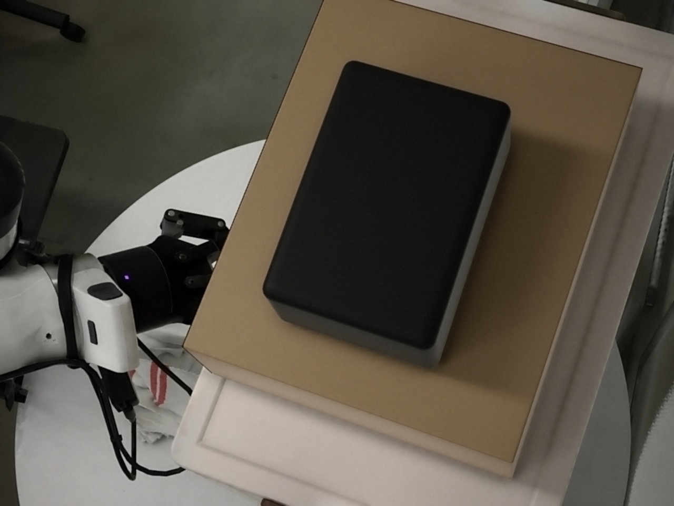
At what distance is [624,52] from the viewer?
99.3 centimetres

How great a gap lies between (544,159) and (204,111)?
195.1cm

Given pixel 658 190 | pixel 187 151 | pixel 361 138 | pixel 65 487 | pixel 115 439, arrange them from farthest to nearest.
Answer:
pixel 187 151 → pixel 65 487 → pixel 115 439 → pixel 658 190 → pixel 361 138

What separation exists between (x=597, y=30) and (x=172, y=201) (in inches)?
40.09

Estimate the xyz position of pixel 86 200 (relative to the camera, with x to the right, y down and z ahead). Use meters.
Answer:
(-0.570, -0.120, 2.721)

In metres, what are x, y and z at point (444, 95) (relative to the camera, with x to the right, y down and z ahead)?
(0.073, -0.107, 0.814)

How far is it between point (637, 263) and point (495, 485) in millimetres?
207

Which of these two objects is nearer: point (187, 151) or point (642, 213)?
point (642, 213)

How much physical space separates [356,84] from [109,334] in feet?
1.011

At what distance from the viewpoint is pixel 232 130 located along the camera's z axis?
2.727 metres

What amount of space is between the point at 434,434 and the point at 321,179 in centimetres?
19.1

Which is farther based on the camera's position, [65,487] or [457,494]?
[65,487]

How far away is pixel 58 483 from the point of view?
1781mm

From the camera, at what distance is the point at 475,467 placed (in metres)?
0.904

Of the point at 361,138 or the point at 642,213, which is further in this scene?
the point at 642,213

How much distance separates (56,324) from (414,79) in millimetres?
375

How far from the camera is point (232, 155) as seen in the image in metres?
1.903

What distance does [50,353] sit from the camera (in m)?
1.000

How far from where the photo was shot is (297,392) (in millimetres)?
872

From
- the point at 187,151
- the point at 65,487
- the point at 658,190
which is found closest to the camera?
the point at 658,190

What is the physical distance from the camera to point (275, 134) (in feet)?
2.964

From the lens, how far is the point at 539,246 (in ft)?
2.794

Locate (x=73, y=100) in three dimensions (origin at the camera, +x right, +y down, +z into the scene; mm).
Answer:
(-617, -357, 2798)
